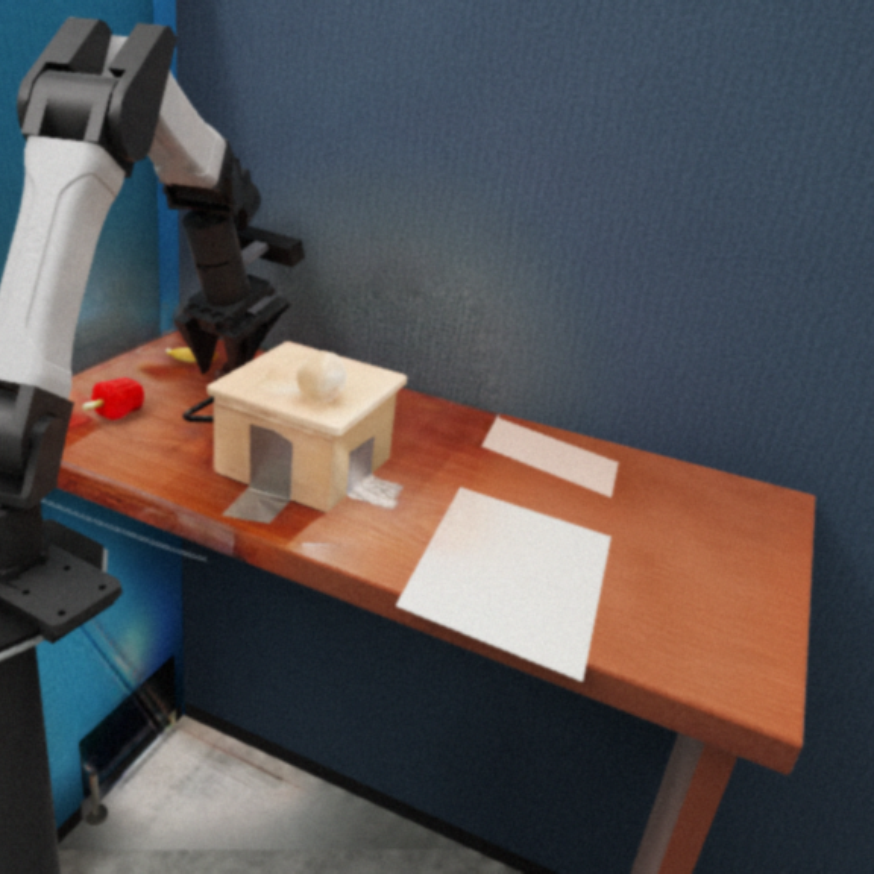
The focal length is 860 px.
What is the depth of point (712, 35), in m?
0.837
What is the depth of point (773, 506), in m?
0.923
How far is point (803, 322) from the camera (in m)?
0.895
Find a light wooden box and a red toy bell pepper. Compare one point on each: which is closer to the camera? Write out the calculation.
Light wooden box: at (322, 466), depth ≈ 82.9 cm
Red toy bell pepper: at (117, 402), depth ≈ 97.4 cm
Comparison: 82.9 < 97.4
Closer to the camera: light wooden box
